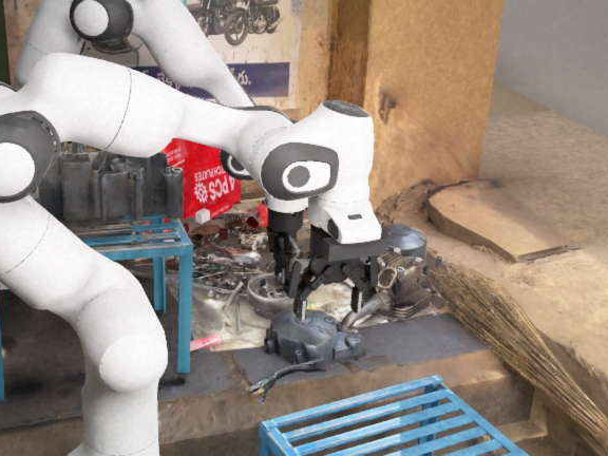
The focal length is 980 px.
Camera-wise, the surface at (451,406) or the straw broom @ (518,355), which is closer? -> surface at (451,406)
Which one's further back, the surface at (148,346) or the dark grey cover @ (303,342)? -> dark grey cover @ (303,342)
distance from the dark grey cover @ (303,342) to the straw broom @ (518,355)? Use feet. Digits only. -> 1.5
